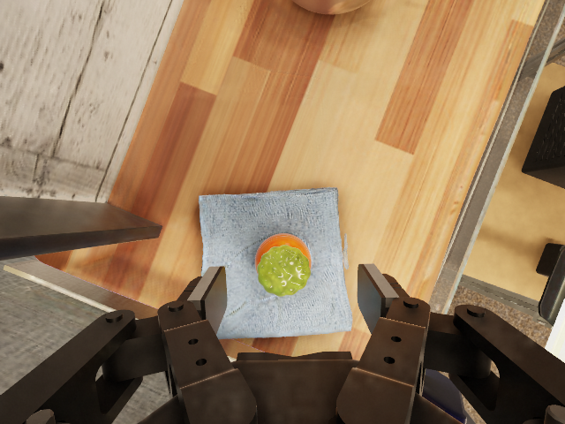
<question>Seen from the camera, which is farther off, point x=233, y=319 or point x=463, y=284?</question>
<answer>Checking point x=233, y=319 against point x=463, y=284, the farther from the camera turns out to be point x=463, y=284.</answer>
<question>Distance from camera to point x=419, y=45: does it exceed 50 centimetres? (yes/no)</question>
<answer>no</answer>
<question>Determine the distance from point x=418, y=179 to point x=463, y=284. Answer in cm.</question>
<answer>Measured point to point, point x=418, y=179 and point x=463, y=284 are 38.7 centimetres apart.</answer>
